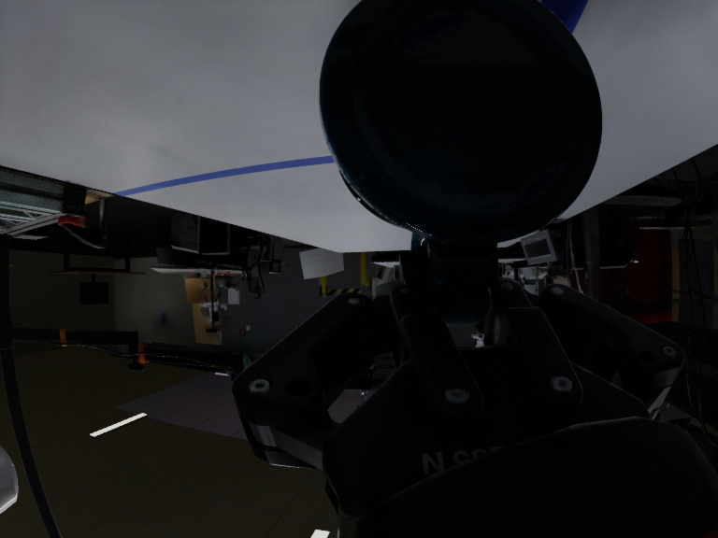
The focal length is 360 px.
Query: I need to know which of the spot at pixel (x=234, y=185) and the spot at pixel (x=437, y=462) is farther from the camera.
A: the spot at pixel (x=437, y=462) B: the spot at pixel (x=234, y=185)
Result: B
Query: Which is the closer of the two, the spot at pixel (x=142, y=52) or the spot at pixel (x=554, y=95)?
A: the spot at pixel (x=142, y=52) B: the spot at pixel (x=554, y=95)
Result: B
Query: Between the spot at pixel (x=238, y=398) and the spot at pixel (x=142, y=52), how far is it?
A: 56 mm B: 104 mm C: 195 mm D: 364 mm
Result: C
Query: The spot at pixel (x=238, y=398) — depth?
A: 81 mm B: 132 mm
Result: A
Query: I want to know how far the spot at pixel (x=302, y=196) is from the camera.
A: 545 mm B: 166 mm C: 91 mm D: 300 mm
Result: A
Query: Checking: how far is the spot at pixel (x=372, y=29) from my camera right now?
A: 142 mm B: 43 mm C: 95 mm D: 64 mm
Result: C
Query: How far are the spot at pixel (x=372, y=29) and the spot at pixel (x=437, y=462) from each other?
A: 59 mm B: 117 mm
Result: B
